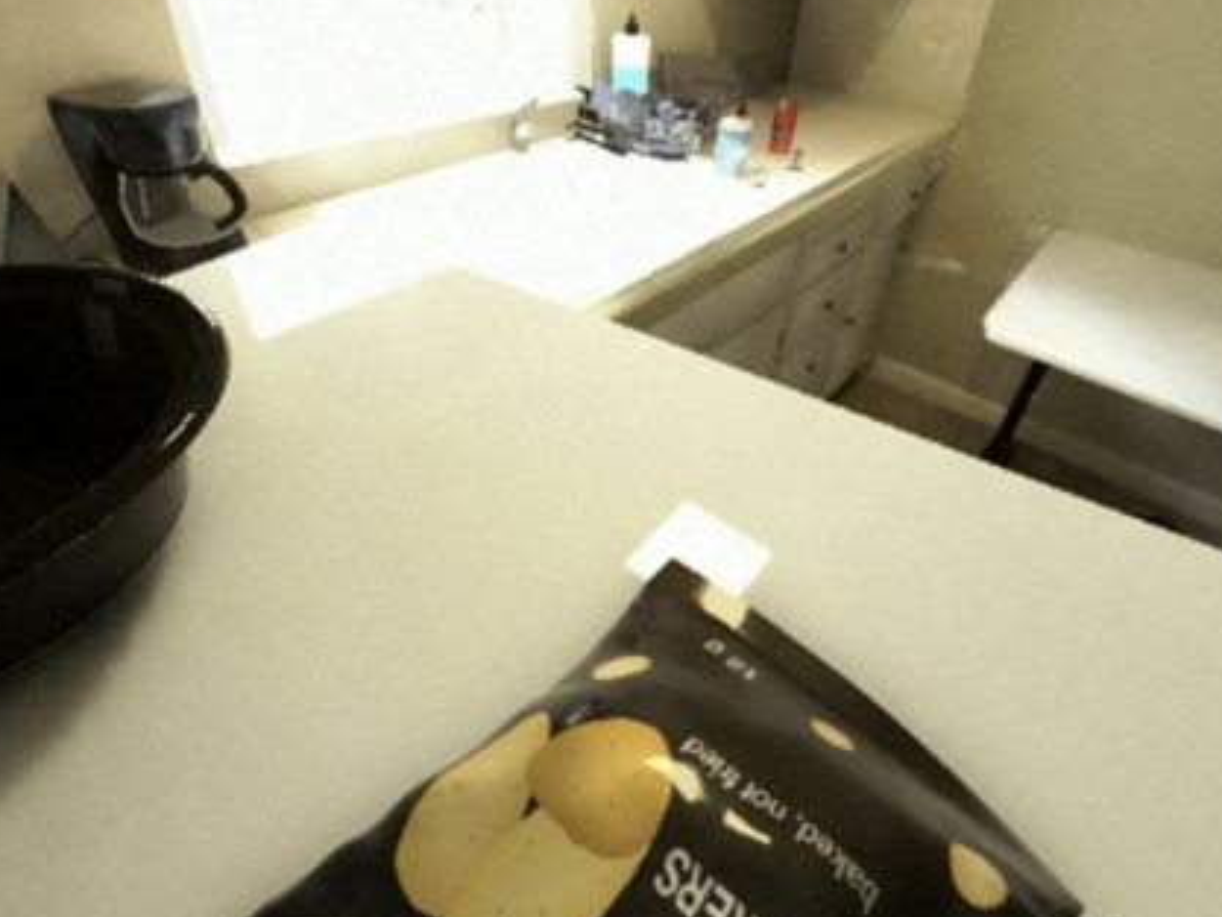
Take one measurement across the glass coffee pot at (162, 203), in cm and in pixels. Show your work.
Physical size: about 16.3 cm
Edge pixels: (123, 209), (242, 193)
Size in the image = sqrt((242 - 123)^2 + (209 - 193)^2) = 120 px
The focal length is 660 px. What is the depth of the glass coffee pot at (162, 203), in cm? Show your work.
Depth = focal length * physical size / size in the image = 660 * 16.3 / 120 = 89.7 cm
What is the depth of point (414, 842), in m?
0.126
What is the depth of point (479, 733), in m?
0.178
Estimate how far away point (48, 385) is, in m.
0.258
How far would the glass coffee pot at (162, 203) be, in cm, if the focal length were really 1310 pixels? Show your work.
Depth = focal length * physical size / size in the image = 1310 * 16.3 / 120 = 177.9 cm
